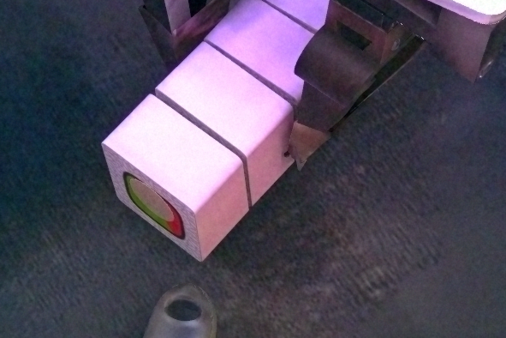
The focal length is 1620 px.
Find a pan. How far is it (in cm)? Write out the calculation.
Position in the image: (195, 298)
Opposite edges: (152, 310), (214, 310)
Size in pixels = 214 - 152 = 62 px
Actual size ≈ 1.9 cm
Depth = focal length · actual size / size in pixels = 1620 · 1.9 / 62 = 49.6 cm
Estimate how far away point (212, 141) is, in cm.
48.4
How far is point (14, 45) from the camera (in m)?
0.578
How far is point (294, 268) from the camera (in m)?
0.535
